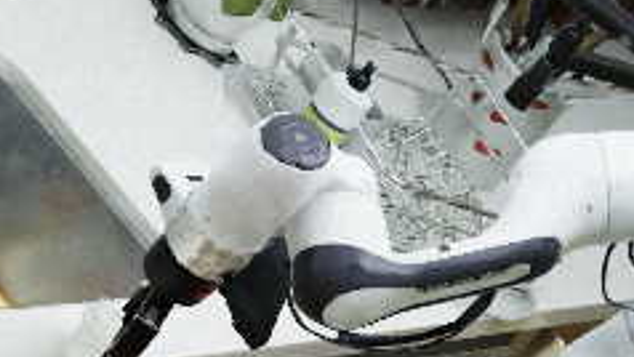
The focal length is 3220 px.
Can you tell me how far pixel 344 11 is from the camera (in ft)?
14.879

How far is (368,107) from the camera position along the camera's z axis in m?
3.829

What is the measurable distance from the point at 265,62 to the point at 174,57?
20.9cm

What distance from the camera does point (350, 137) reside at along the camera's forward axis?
391.8 centimetres

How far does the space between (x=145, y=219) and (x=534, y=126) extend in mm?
828

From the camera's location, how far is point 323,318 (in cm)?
303.4

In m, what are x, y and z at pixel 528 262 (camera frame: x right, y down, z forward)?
(0.201, 0.080, 3.065)

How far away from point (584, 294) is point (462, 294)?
1.263m

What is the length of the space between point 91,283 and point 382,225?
68.0 cm

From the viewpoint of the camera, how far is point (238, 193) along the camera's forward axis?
3023 mm

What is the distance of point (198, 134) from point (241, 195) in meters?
0.882

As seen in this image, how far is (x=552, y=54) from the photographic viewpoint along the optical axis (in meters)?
3.846

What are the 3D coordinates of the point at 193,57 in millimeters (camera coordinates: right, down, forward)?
(-156, -153, 4067)

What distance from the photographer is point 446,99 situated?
4.270m

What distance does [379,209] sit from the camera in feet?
10.106

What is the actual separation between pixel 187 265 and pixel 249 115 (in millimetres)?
943

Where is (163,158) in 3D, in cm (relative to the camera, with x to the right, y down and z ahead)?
(-18.0, -2.4, 378.5)

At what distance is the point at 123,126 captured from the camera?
3.780 m
